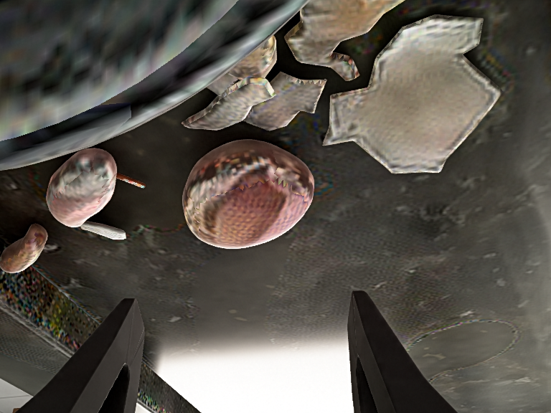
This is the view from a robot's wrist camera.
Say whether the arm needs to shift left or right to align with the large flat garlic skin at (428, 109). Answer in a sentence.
Relative to the end effector, the large flat garlic skin at (428, 109) falls on the right.
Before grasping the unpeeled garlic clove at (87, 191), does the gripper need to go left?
Yes.
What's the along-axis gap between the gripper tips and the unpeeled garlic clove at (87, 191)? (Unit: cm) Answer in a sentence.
The fingertips would draw level with the unpeeled garlic clove at (87, 191) after a forward move of 3.1 cm.
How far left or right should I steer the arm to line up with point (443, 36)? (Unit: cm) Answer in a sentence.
The left-right offset of point (443, 36) with respect to the end effector is 4.5 cm right.
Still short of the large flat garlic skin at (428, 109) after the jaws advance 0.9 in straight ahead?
Yes.
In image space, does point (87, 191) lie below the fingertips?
No.
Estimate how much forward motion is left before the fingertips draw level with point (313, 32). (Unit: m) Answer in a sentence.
The axial distance from the jaws to point (313, 32) is 0.032 m.
